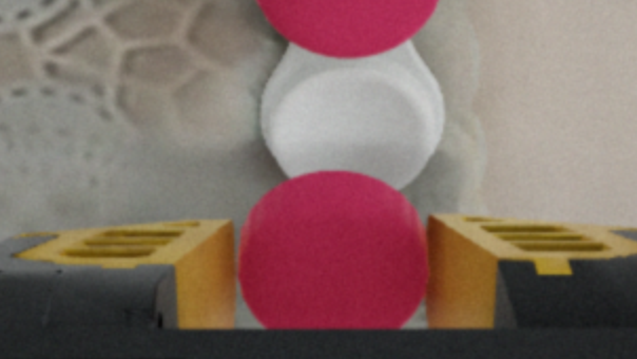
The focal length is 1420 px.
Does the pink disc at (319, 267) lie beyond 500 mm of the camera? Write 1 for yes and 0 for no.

0

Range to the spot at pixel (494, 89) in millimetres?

Estimated at 232 mm.

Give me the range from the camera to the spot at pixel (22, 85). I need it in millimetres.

232 mm from the camera.

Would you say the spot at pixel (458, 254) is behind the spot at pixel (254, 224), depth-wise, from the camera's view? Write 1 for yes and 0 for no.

0

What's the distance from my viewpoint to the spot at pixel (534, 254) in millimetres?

It's 153 mm away.

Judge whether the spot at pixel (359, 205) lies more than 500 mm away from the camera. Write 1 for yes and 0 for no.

0

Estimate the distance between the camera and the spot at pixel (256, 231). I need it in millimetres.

I'd estimate 204 mm.

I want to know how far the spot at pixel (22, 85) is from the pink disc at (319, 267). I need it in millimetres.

About 62 mm apart.

